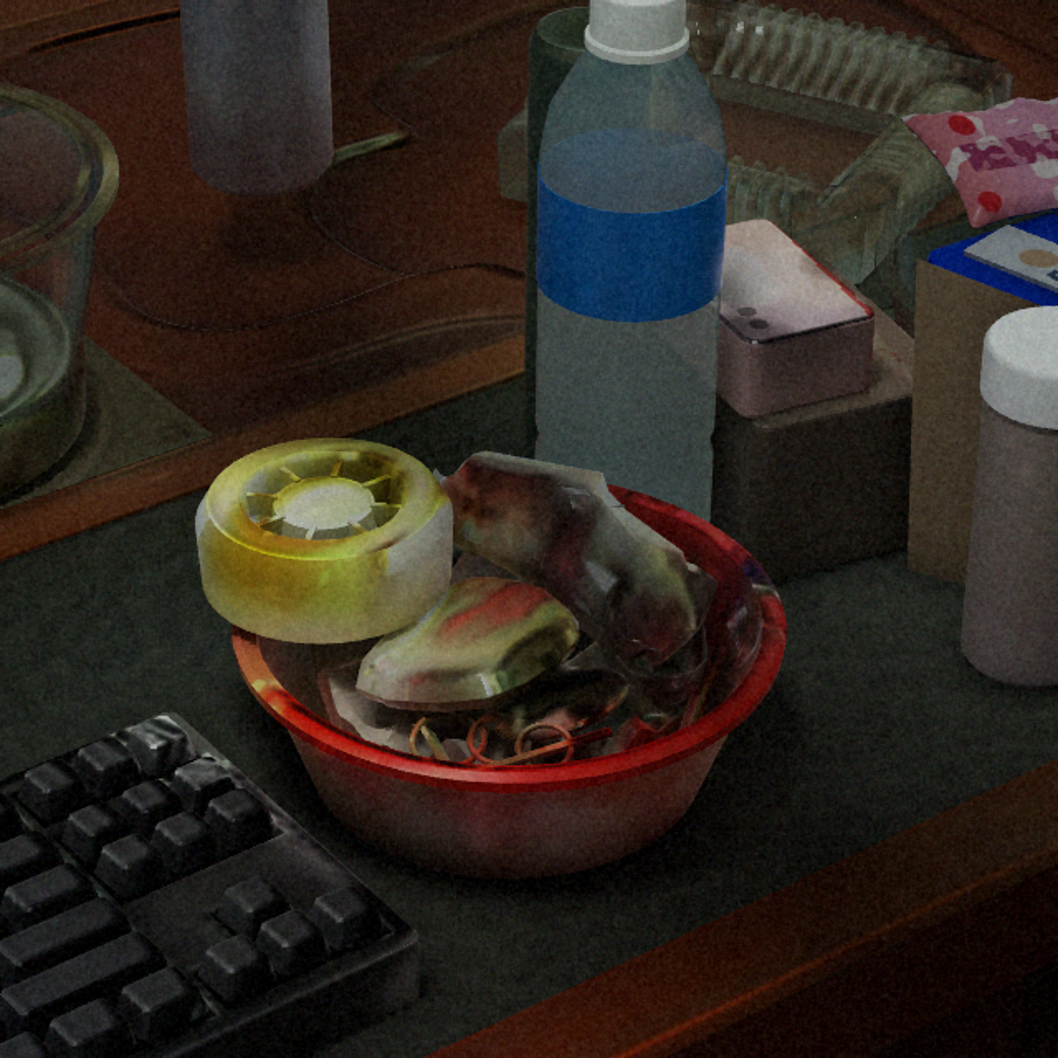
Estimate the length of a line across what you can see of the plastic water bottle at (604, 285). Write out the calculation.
True size ≈ 6.1 cm
Opposite edges: (537, 284), (720, 288)
Apparent size = √((720 - 537)² + (288 - 284)²) = 183 px
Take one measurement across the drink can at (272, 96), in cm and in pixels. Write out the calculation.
True size ≈ 5.7 cm
Opposite edges: (185, 100), (330, 95)
Apparent size = √((330 - 185)² + (100 - 95)²) = 145 px
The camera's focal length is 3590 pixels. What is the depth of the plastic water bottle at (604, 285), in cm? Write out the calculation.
Distance from the camera = focal length · true size / apparent size = 3590 · 6.1 / 183 = 119.7 cm
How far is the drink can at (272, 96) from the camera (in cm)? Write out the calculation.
Distance from the camera = focal length · true size / apparent size = 3590 · 5.7 / 145 = 141.1 cm
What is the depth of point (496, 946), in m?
1.092
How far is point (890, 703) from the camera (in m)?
1.204
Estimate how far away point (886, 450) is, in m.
1.254
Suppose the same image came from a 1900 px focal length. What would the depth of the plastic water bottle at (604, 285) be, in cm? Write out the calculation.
Distance from the camera = focal length · true size / apparent size = 1900 · 6.1 / 183 = 63.3 cm
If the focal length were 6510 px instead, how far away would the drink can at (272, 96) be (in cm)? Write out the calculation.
Distance from the camera = focal length · true size / apparent size = 6510 · 5.7 / 145 = 255.9 cm
